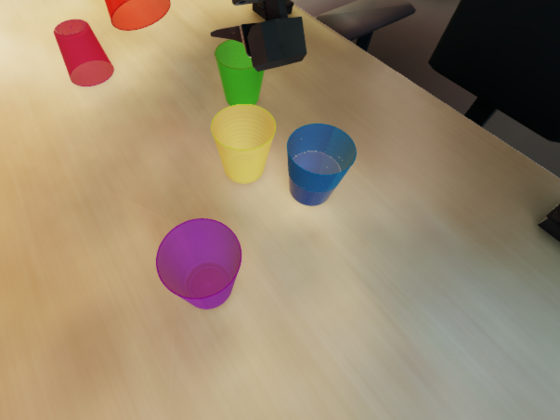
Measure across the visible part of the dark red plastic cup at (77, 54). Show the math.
True size ≈ 6.5 cm
Edges: (64, 61), (100, 43)
Size in the image = √((100 − 64)² + (61 − 43)²) = 40 px
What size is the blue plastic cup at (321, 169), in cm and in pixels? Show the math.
True size ≈ 9.7 cm
Edges: (321, 123), (321, 203)
Size in the image = 203 − 123 = 80 px
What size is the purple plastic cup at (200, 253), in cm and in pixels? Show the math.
True size ≈ 7.9 cm
Edges: (184, 300), (212, 219)
Size in the image = √((212 − 184)² + (300 − 219)²) = 86 px
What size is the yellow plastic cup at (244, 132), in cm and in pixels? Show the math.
True size ≈ 9.7 cm
Edges: (235, 104), (259, 176)
Size in the image = √((259 − 235)² + (176 − 104)²) = 76 px
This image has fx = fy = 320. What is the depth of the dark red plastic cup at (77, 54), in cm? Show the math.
Distance = focal length × true size ÷ size in the image = 320 × 6.5 ÷ 40 = 52.0 cm
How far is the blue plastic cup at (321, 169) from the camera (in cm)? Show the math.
Distance = focal length × true size ÷ size in the image = 320 × 9.7 ÷ 80 = 38.8 cm
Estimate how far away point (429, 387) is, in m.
0.296
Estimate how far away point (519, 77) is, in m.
0.808
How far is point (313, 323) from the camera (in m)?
0.329
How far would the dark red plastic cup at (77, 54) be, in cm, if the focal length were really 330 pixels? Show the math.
Distance = focal length × true size ÷ size in the image = 330 × 6.5 ÷ 40 = 53.6 cm
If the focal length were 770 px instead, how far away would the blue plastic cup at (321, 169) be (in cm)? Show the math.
Distance = focal length × true size ÷ size in the image = 770 × 9.7 ÷ 80 = 93.4 cm
